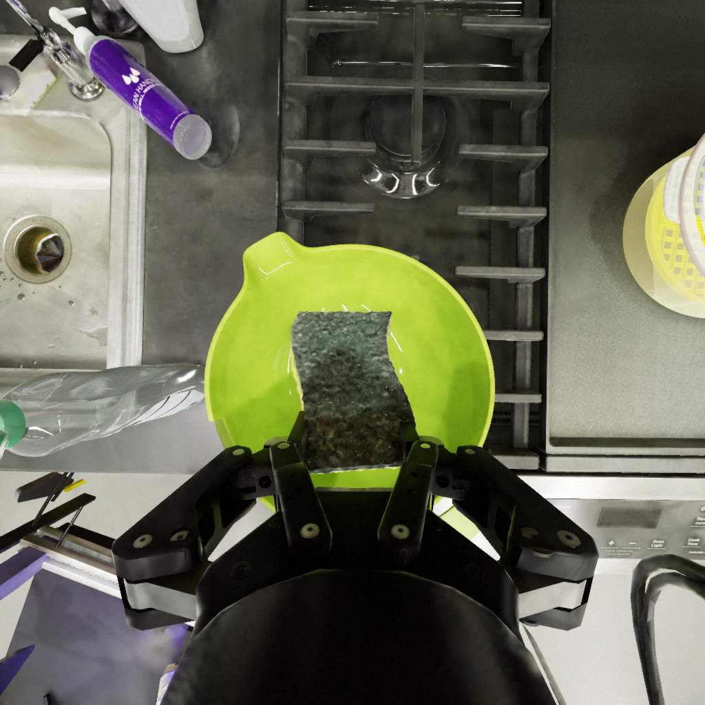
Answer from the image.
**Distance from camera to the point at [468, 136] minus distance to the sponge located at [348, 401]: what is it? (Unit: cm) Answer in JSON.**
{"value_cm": 18.3}

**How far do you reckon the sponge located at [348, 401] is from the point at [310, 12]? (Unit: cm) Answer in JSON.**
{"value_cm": 36.0}

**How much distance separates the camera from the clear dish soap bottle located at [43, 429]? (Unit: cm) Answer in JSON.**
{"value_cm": 19.0}

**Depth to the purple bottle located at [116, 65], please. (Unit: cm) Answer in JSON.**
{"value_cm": 33.7}

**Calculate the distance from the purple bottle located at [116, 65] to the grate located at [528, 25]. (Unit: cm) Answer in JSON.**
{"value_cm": 42.5}

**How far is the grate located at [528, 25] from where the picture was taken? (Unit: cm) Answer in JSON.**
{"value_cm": 28.4}

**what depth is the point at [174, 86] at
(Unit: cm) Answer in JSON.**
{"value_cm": 38.9}

